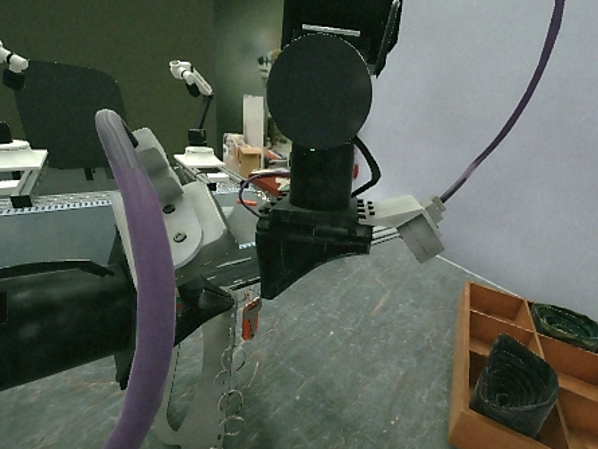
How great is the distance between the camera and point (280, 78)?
0.145 m

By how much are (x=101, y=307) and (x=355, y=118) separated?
17.7 cm

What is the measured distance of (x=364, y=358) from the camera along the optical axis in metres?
0.364

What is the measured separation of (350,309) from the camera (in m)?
0.449

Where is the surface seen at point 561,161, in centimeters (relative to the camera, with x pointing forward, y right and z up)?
(46.6, 50.0, 11.8)

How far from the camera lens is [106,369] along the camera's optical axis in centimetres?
34.4

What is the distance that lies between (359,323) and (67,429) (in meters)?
0.336

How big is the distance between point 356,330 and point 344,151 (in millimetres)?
293

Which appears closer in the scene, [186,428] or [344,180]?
[344,180]

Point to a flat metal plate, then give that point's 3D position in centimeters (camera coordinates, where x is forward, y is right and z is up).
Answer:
(196, 428), at (26.8, -8.7, -18.3)

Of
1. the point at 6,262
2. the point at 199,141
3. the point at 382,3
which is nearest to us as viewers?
the point at 382,3

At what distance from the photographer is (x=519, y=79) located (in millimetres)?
499

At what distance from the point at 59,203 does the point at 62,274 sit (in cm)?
74.8

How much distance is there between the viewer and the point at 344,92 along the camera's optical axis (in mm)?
141

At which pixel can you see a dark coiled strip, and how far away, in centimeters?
(505,382), 28.3 centimeters

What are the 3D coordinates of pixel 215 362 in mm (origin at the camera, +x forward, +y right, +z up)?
(286, -77, -134)

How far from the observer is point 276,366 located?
35.1cm

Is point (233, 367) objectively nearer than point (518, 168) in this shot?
Yes

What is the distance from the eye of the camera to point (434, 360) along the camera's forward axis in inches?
14.28
